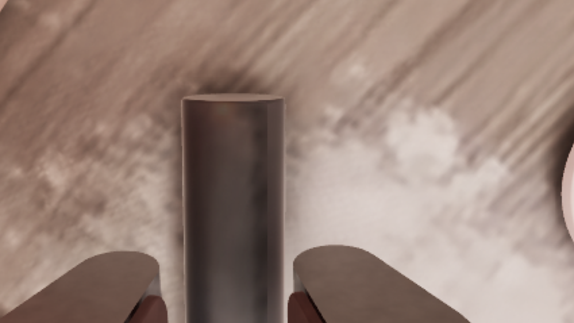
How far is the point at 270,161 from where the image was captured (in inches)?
8.56

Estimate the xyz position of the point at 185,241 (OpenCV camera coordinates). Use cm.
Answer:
(-3.0, 2.3, 22.6)

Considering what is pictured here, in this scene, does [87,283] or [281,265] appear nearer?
[87,283]

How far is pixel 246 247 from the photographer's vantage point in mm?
217

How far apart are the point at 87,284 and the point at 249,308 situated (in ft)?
0.188

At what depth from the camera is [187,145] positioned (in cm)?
21.9

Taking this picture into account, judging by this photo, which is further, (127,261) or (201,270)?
(201,270)

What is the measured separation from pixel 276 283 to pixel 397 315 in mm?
67

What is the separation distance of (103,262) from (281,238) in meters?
0.058

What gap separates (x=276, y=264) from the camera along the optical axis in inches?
8.83

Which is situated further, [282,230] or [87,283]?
[282,230]

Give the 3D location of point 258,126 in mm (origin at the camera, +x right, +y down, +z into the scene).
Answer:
(-8, -10, 213)

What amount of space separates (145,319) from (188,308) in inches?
2.39

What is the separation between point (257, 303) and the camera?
0.725 ft

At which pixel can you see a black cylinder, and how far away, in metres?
(239, 149), 0.212 metres

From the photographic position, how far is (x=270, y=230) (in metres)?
0.221

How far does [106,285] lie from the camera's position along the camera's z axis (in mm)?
176

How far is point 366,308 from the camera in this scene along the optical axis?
0.166 metres
